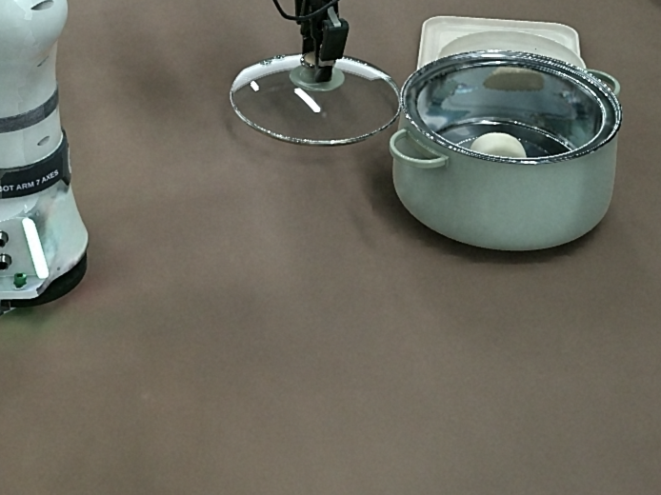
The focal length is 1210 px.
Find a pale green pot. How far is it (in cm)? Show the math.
Pixel: (530, 206)
Edge pixels: (392, 135), (616, 164)
Size in the image = √((616 − 392)² + (164 − 135)²) = 226 px
True size ≈ 24.3 cm
Distance = focal length × true size / size in the image = 1210 × 24.3 / 226 = 130.1 cm
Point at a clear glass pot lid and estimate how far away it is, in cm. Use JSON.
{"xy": [274, 80], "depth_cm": 158.7}
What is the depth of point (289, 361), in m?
1.228
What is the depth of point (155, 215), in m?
1.446
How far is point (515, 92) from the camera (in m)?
1.471
